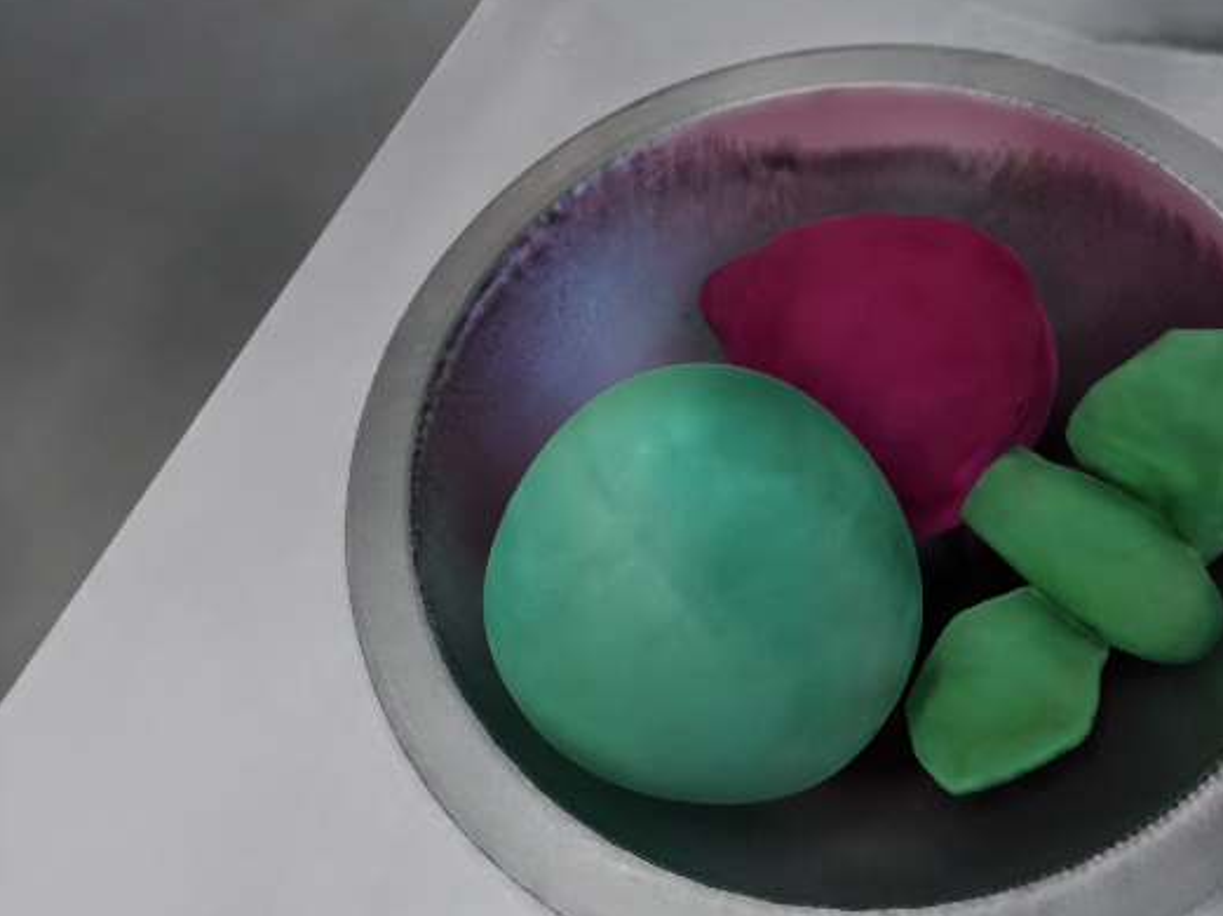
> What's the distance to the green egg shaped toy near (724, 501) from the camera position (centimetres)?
Around 12.1 cm.
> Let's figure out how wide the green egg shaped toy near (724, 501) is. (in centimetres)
Around 6.1 cm, I'd say.
